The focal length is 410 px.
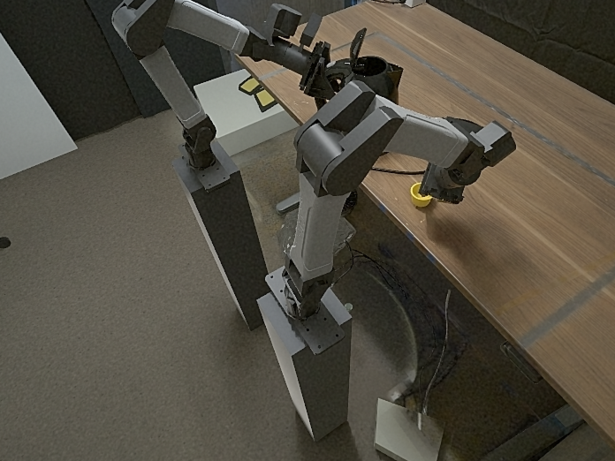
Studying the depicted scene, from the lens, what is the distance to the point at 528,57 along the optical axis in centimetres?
128.9

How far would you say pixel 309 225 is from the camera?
0.603 m

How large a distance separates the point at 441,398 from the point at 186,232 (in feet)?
4.520

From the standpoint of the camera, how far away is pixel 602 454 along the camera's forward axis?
84.3 cm

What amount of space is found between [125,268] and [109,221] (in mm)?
343

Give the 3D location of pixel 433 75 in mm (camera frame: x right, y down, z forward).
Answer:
(387, -477, 1267)

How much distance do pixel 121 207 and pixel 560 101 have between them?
201.9 cm

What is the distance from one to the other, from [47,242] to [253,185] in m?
1.079

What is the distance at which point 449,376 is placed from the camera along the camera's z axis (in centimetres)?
157.3

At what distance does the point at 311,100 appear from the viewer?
4.047ft

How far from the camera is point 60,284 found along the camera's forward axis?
1.940 meters

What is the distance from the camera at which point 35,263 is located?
2023 mm

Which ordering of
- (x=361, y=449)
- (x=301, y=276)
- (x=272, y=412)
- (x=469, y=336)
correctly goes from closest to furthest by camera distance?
1. (x=301, y=276)
2. (x=361, y=449)
3. (x=272, y=412)
4. (x=469, y=336)

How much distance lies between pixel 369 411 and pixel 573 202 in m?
1.004

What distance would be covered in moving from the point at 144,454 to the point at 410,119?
1.520 m

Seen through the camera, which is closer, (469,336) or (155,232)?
(469,336)

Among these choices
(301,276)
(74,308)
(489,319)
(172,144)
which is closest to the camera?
(301,276)

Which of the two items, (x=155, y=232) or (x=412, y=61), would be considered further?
(x=155, y=232)

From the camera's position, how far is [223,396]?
1.586 m

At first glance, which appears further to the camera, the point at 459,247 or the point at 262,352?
the point at 262,352

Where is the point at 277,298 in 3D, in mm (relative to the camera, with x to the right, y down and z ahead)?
(-60, 136, 830)

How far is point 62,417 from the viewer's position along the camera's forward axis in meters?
1.579

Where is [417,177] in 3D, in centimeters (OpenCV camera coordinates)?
(27.2, -13.2, 101.9)
